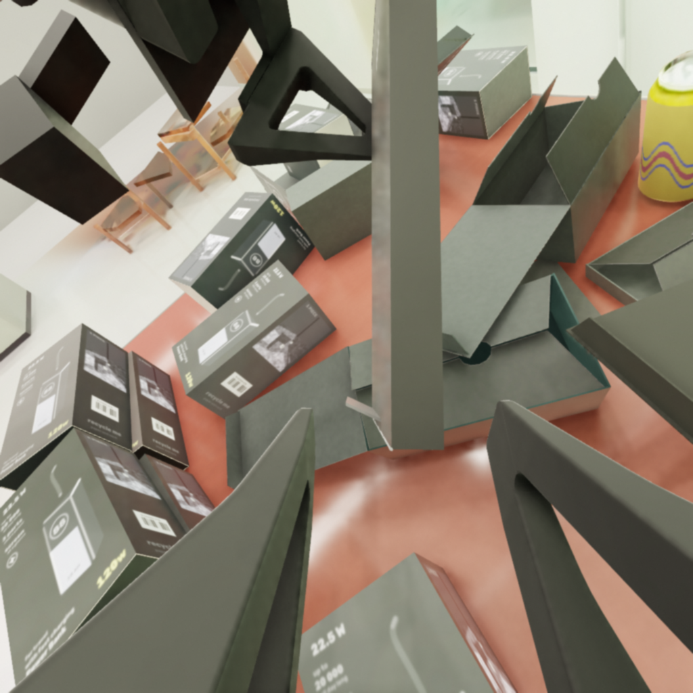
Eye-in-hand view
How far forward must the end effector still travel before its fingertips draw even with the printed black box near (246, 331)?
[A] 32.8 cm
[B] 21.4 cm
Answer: A
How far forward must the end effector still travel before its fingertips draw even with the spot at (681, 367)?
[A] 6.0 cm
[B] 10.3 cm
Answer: B
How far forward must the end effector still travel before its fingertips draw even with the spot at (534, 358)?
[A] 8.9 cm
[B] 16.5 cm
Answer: B
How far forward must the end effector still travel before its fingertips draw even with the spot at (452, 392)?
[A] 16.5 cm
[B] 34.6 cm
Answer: A
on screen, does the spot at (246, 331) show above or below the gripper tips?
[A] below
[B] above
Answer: B
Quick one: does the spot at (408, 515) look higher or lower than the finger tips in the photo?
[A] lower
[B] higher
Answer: A
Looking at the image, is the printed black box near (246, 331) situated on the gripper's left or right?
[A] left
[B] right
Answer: A
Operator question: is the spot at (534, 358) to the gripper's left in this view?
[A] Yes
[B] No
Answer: B
